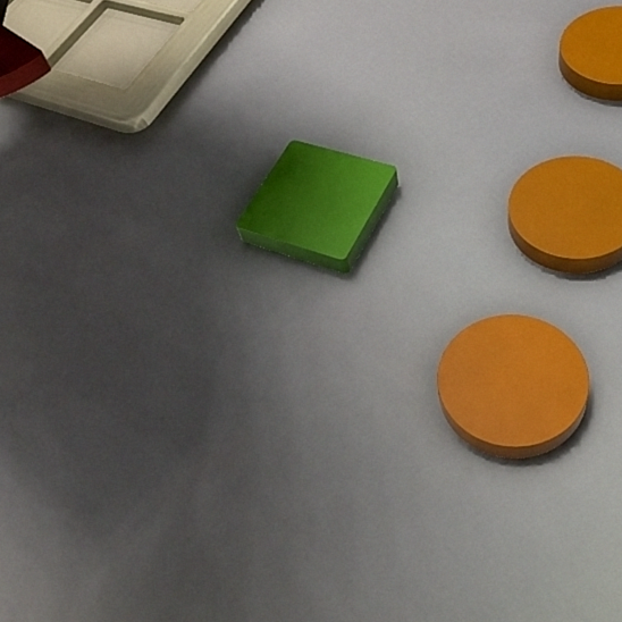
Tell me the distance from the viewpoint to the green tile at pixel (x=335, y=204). about 168 mm
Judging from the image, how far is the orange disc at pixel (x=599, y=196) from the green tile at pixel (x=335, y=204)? about 52 mm
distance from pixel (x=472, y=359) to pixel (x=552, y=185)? about 42 mm
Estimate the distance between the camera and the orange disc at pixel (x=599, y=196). about 158 mm
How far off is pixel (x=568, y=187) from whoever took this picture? about 160 mm
